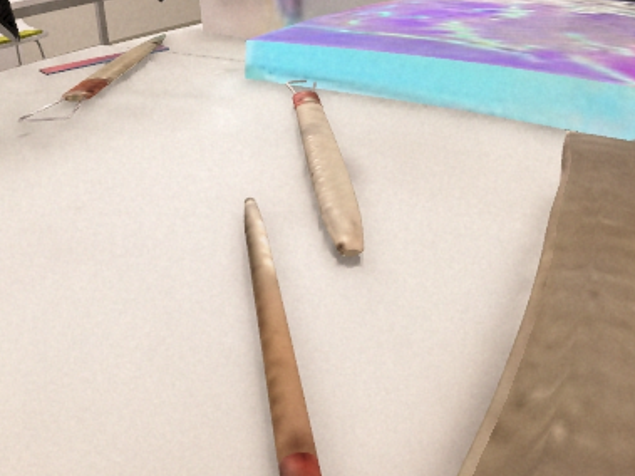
From the camera, how far is the surface at column 531, row 393 (metres)? Just the number.

0.095

I'd like to know the distance between the colourful irregular slab at column 612, row 44 and the surface at column 310, row 118. In metres, please. Just the number.

0.244

Which of the surface at column 630, row 171 and the colourful irregular slab at column 612, row 44 is the camera farther from?

colourful irregular slab at column 612, row 44

